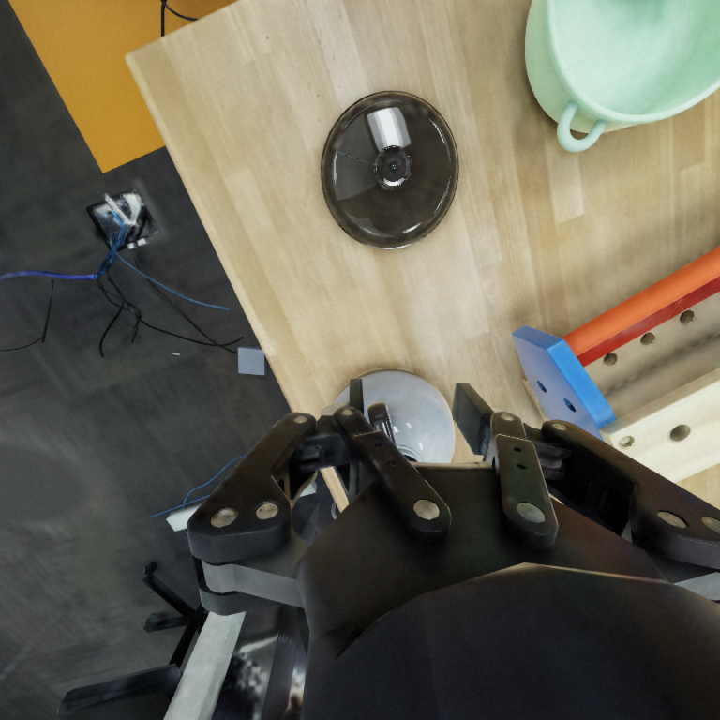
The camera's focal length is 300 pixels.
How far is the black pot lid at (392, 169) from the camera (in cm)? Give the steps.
Physical size ~ 12.1 cm
Edge pixels: (320, 169), (459, 169)
Size in pixels = 459 - 320 = 139 px
Depth = focal length * physical size / size in pixels = 300 * 12.1 / 139 = 26.1 cm
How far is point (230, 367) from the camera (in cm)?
113.3
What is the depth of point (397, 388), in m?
0.282
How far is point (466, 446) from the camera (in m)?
0.362
